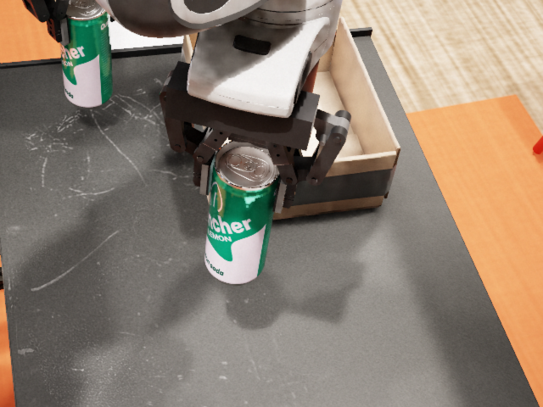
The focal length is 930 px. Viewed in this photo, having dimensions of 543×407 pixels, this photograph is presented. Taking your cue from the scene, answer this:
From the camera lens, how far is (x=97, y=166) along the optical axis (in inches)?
40.37

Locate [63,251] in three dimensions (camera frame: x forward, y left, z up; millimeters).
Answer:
(952, 214, -49)

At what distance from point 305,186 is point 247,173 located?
0.263 meters

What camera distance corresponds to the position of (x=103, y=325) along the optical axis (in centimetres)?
90.4

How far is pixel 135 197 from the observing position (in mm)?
1005

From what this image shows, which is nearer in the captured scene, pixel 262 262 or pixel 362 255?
pixel 262 262

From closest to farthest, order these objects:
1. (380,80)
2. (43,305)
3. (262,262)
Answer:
(262,262), (43,305), (380,80)

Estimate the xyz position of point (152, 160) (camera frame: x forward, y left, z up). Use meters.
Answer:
(1.039, 0.134, 0.048)

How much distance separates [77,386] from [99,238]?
0.169 m

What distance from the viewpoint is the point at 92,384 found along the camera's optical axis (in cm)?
86.5

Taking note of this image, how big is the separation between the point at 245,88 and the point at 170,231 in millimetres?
469

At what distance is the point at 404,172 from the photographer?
1.071 meters

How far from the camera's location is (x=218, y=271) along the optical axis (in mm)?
778

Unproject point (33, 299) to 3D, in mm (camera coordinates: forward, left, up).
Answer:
(913, 234, -95)

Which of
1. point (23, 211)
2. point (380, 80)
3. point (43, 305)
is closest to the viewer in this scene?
point (43, 305)

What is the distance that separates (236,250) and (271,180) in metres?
0.076

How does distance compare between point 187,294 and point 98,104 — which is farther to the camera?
point 98,104

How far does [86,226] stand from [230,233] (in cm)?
28.9

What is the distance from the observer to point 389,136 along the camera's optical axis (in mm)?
970

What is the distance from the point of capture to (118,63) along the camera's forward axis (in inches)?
44.42

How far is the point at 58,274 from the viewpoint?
0.934 m

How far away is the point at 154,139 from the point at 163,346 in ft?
0.878

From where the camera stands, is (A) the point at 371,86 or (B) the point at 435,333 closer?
(B) the point at 435,333
